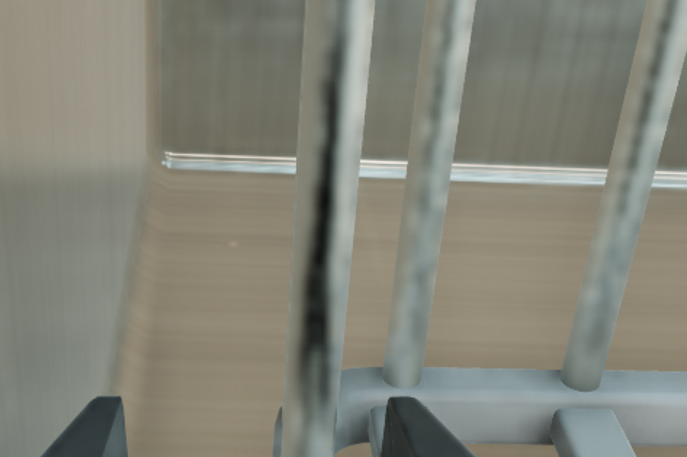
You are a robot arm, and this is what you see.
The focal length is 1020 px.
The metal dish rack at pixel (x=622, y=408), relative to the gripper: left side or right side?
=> Measured against the claw, the metal dish rack lies right.
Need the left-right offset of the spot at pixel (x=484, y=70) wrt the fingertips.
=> Measured left/right from the fingertips, the spot at pixel (x=484, y=70) sits 6.9 cm right.
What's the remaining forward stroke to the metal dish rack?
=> Looking down the gripper's axis, the fingertips are behind the metal dish rack by 3.9 cm.
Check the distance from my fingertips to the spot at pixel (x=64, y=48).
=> The Euclidean distance from the gripper fingertips to the spot at pixel (x=64, y=48) is 6.1 cm.
